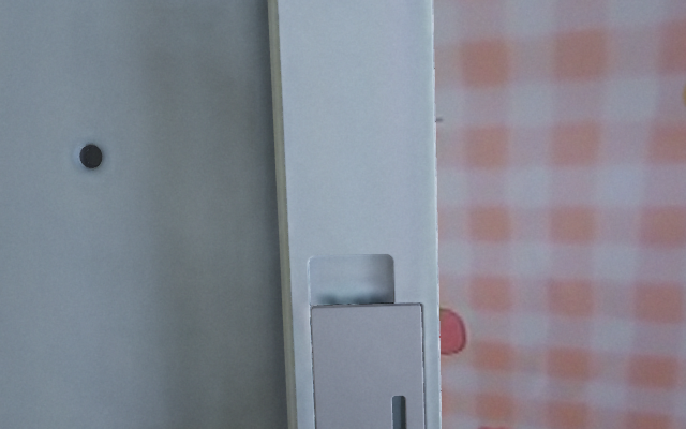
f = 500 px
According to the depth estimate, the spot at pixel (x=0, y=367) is 3.5 inches from the camera.
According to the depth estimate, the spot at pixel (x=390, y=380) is 3.0 inches from the camera.
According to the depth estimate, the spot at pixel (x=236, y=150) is 3.3 inches from the camera.
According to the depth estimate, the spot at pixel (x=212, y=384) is 3.4 inches from the camera.
